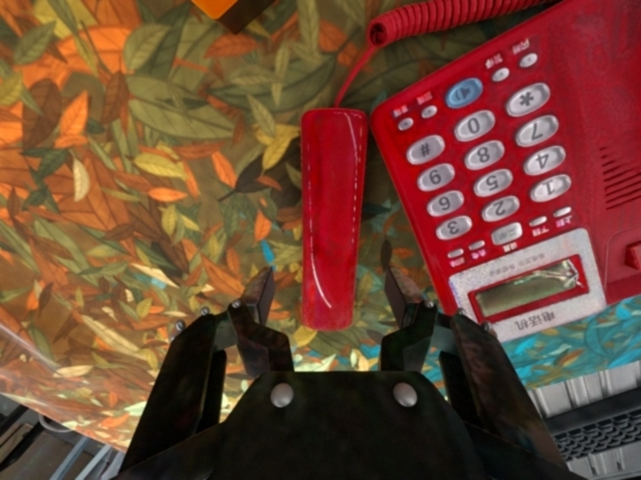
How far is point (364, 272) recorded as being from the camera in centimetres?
22.7

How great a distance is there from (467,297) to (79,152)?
321 millimetres

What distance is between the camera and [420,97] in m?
0.144

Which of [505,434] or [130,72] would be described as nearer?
[505,434]

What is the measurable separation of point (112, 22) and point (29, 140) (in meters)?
0.117

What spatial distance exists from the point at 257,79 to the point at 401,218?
15.5cm

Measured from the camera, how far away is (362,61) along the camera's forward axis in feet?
0.490

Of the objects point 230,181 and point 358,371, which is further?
point 230,181

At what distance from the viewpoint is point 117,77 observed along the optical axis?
16.5 cm

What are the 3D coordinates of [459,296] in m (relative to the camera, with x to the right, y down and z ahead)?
(0.103, 0.042, 0.177)

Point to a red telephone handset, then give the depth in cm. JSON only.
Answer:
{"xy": [329, 257], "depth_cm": 17.9}

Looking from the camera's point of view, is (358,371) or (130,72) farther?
(130,72)

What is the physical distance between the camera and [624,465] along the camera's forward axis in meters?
0.420

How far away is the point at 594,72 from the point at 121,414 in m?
0.625

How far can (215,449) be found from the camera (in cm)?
5.6

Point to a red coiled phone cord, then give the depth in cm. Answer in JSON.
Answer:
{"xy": [394, 19], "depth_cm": 13.5}

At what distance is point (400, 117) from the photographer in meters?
0.148

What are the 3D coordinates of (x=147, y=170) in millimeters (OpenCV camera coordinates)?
(-142, -57, 194)

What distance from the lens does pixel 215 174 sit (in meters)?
0.191
